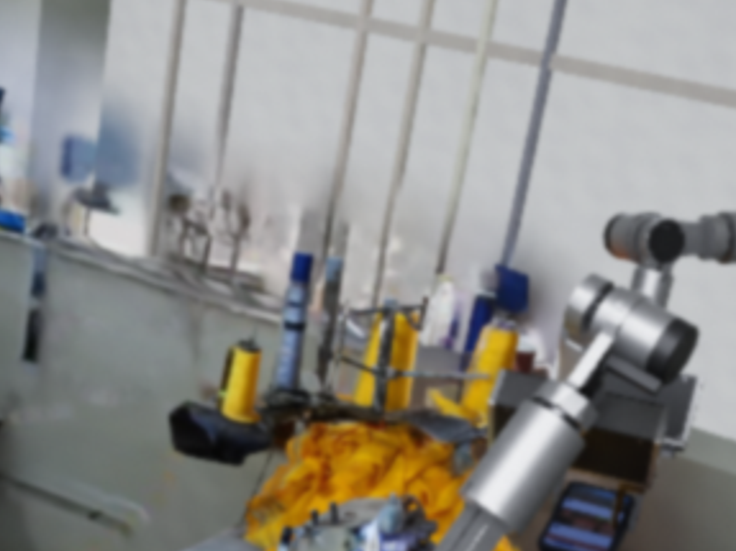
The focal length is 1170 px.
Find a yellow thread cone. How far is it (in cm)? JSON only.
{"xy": [242, 370], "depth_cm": 160.0}
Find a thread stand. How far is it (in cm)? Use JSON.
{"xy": [319, 403], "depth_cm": 177.5}
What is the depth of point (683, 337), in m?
0.898
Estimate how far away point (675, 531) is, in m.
2.007
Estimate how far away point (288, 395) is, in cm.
171.7
